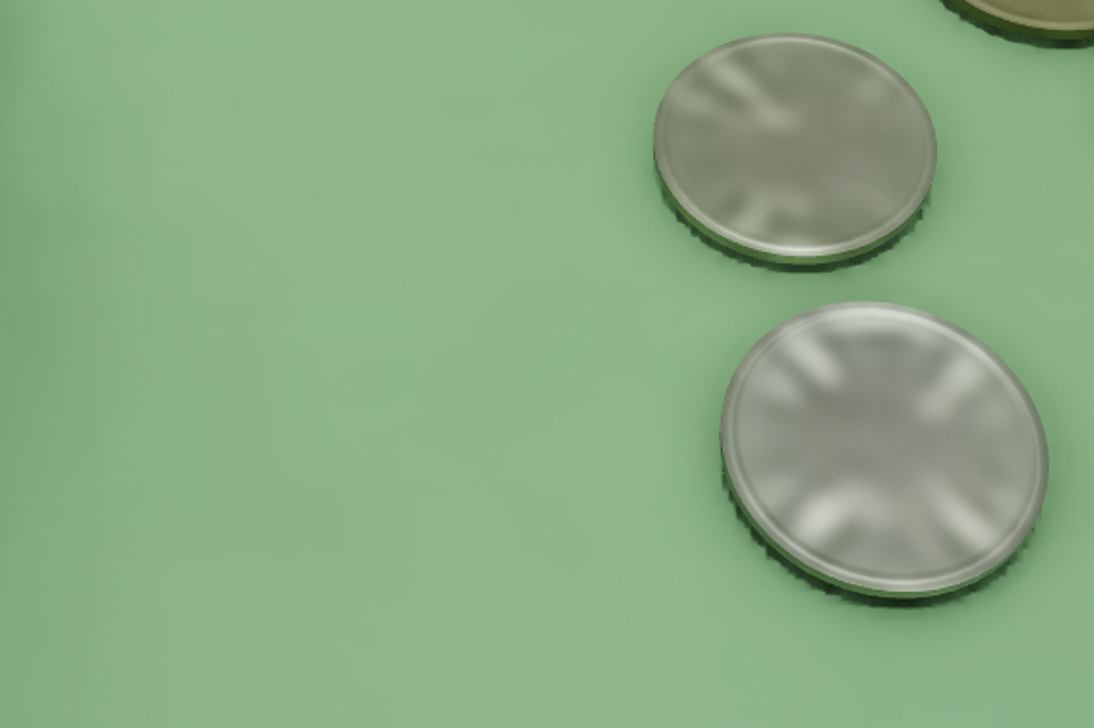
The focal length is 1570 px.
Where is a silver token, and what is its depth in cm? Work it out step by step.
Position in the image: (816, 424)
Edge pixels: (721, 449), (1046, 449)
Size in the image = 1046 - 721 = 325 px
Actual size: about 2.4 cm
Distance = focal length * actual size / size in the image = 1570 * 2.4 / 325 = 11.6 cm
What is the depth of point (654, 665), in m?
0.114
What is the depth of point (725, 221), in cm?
13.3
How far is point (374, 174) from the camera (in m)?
0.142
